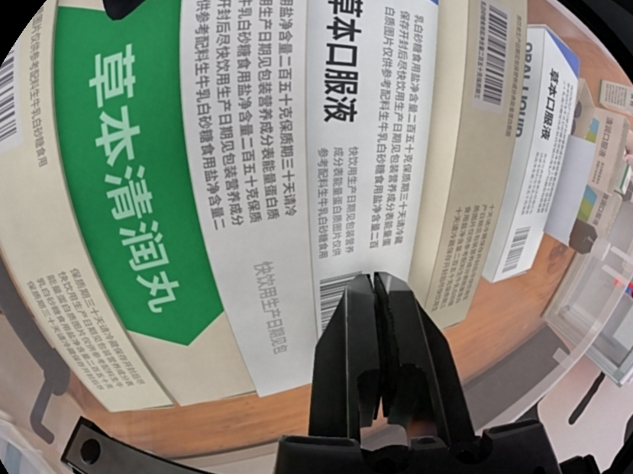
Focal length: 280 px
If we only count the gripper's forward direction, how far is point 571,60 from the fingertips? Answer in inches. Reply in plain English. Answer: About 2.0 inches along the axis.
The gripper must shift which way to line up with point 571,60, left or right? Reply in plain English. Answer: Right!
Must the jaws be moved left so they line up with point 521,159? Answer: No.
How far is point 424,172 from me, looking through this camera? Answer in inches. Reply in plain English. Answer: About 3.7 inches.
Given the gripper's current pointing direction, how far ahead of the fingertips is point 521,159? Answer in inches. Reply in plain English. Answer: About 1.6 inches along the axis.
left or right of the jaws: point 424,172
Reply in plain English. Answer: Hmm, right.
